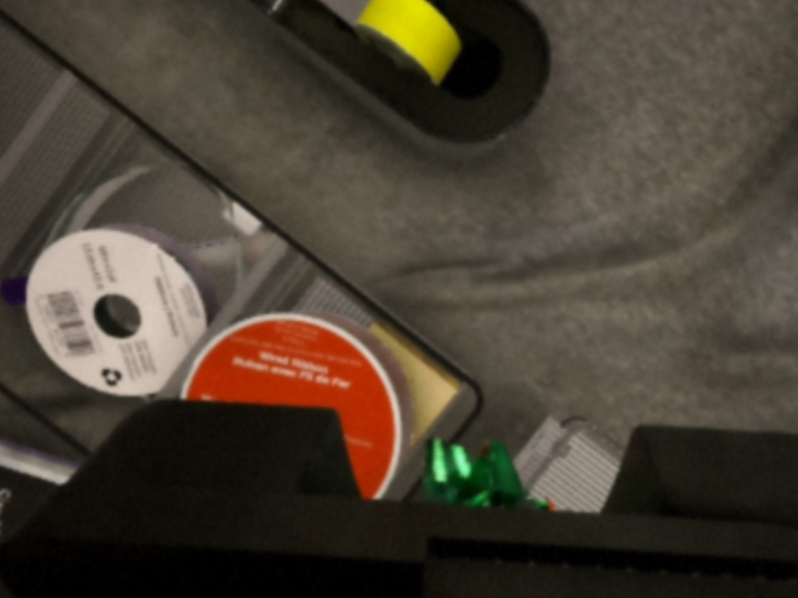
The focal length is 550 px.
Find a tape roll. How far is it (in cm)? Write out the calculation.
Pixel: (407, 27)
Opposite edges: (367, 6), (452, 63)
Size in pixels = sqrt((452 - 367)^2 + (63 - 6)^2) = 102 px
True size ≈ 3.9 cm
Distance from the camera = focal length * true size / size in pixels = 550 * 3.9 / 102 = 21.0 cm
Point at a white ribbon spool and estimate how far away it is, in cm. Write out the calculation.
Pixel: (95, 350)
Opposite edges: (94, 180), (143, 395)
Size in pixels = sqrt((143 - 94)^2 + (395 - 180)^2) = 221 px
True size ≈ 10.8 cm
Distance from the camera = focal length * true size / size in pixels = 550 * 10.8 / 221 = 26.9 cm
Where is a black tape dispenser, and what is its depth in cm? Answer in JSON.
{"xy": [484, 84], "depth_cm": 25.9}
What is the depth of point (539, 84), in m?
0.211
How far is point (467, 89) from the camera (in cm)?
25.9
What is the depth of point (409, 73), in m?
0.221
